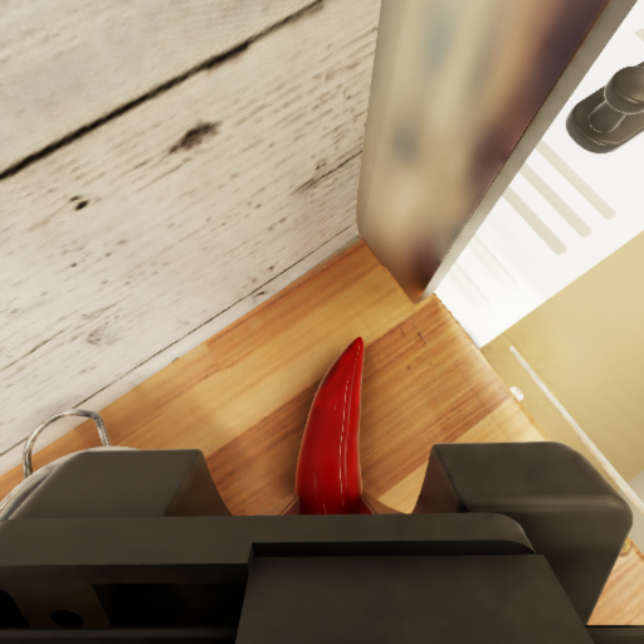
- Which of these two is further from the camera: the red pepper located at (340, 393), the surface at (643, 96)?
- the surface at (643, 96)
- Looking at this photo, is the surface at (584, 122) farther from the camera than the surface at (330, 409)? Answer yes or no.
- yes
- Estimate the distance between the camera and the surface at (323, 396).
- 145 mm
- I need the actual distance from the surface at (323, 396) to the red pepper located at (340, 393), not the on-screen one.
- 7 mm
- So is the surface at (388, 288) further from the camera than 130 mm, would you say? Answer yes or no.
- yes
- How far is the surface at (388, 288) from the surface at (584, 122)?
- 147 mm
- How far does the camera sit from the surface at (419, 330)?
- 174 mm
